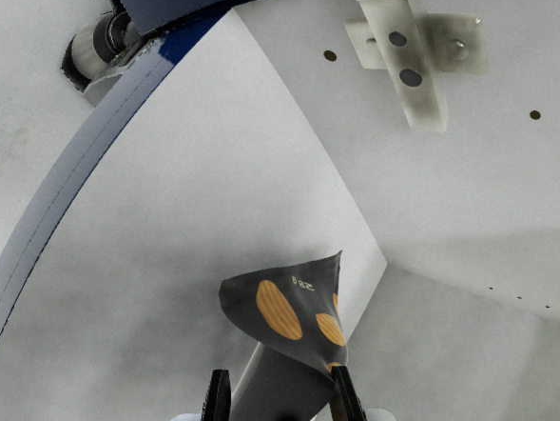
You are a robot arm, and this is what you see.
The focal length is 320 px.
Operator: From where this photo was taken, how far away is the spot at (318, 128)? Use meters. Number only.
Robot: 0.188
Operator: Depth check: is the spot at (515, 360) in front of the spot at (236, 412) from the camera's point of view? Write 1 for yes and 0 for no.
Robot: 0
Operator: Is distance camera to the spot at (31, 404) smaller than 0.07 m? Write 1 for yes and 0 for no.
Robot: 0
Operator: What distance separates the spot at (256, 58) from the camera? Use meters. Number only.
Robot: 0.145
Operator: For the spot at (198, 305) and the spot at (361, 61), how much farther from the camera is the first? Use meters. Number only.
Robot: 0.043
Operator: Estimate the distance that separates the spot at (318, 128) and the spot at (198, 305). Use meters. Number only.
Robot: 0.123
